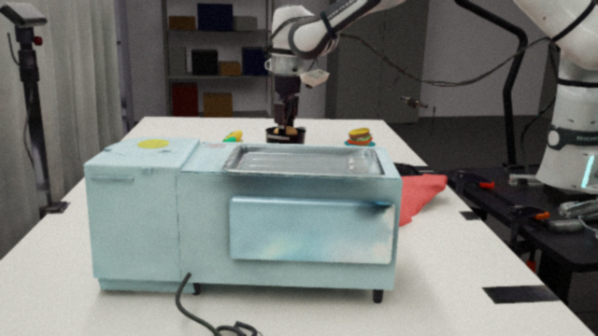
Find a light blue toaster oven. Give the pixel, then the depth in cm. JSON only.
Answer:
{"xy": [140, 222], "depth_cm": 76.7}

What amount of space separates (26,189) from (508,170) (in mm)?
1301

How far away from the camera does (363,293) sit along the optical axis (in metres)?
0.84

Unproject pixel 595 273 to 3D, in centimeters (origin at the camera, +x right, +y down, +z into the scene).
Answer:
(144.8, 51.3, 259.2)

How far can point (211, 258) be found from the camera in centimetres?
78.1

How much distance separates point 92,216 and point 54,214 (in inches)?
15.81

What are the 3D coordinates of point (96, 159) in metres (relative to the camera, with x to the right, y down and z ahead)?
(-0.292, -0.013, 0.767)

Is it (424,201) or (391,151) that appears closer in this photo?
(424,201)

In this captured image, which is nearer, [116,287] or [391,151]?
[116,287]

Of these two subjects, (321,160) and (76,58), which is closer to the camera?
(321,160)

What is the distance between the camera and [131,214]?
763 millimetres

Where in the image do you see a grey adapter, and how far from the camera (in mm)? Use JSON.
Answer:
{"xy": [558, 227], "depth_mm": 1141}

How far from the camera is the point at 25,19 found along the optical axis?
958 mm

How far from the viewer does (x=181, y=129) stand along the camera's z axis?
1.85 m

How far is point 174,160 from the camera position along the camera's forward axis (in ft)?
2.53

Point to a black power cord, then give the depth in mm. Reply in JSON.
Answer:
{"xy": [186, 314], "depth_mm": 712}

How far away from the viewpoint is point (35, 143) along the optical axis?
1.08 m

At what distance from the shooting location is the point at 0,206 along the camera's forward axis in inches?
45.49

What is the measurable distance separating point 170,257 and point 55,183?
2.528ft

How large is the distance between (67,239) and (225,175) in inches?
17.06
